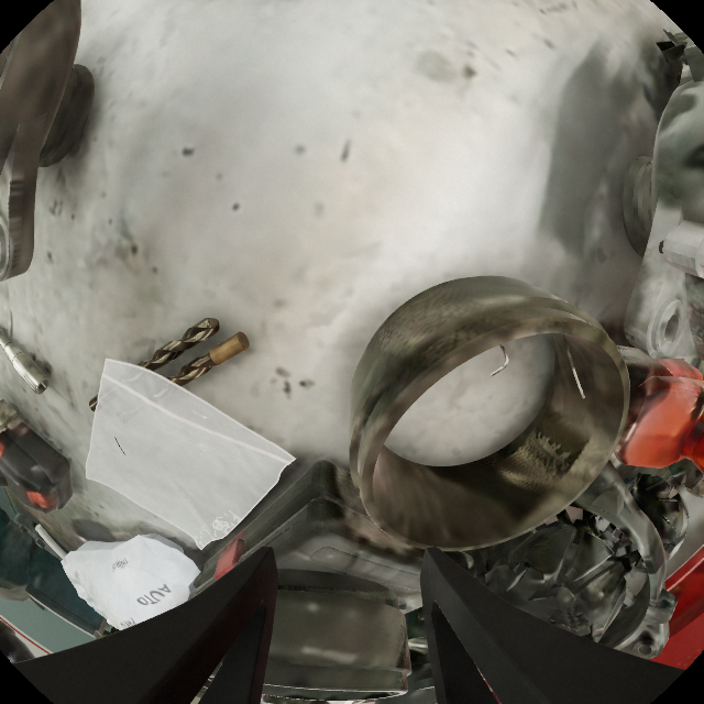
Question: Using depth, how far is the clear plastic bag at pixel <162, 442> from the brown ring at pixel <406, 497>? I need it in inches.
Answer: Approx. 5.3 inches.

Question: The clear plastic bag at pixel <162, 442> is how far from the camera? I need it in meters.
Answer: Approx. 0.153 meters.

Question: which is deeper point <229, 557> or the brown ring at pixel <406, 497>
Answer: Point <229, 557>.

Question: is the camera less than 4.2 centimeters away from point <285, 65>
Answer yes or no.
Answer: No.

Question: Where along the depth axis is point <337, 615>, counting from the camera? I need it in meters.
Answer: Approx. 0.112 meters.

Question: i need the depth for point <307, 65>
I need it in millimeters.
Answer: Approx. 89 millimeters.

